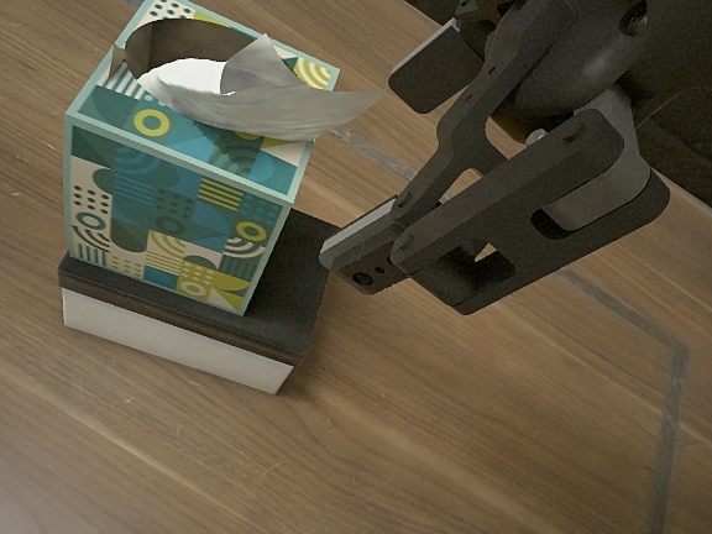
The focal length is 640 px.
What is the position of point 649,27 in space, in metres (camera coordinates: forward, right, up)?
(0.128, 0.060, 0.049)

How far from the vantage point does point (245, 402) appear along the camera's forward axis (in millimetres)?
484

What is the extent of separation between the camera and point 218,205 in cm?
33.5

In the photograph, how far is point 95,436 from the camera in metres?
0.439

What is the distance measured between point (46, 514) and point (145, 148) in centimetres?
24.8

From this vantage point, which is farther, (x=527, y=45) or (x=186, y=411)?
(x=186, y=411)

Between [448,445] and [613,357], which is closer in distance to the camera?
[448,445]

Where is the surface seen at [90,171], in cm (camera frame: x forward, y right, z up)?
(33.0, -13.2, 4.8)

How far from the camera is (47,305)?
47.2 cm

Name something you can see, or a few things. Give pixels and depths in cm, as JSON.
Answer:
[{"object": "teal patterned tissue box", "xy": [226, 192], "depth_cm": 32.5}, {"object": "white tissue", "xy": [279, 111], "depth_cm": 31.9}, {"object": "black-lidded white box", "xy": [127, 330], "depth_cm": 45.4}]

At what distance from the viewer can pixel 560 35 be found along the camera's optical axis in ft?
0.501

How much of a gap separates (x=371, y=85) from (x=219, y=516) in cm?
46.9

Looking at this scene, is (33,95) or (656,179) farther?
(33,95)

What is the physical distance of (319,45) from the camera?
28.05 inches

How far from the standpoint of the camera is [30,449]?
0.423 metres

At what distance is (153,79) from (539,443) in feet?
1.395

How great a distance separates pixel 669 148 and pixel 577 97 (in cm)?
75.6

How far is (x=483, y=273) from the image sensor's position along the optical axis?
156 mm
